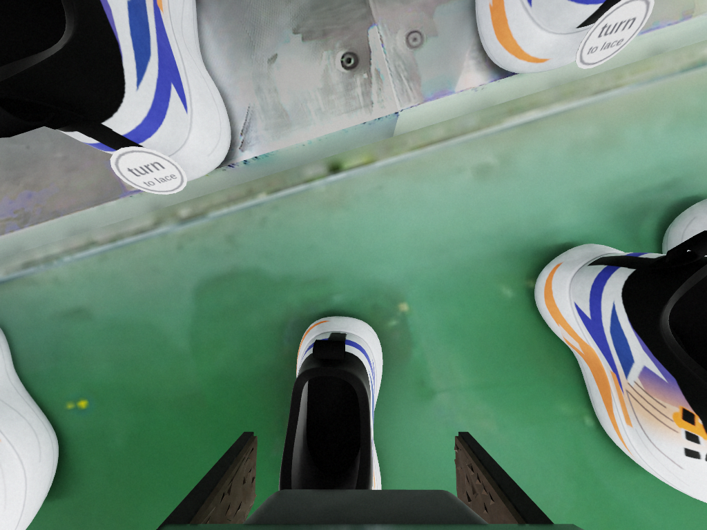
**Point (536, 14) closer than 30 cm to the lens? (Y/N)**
Y

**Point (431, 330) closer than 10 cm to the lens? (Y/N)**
N

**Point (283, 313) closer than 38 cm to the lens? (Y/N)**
Y

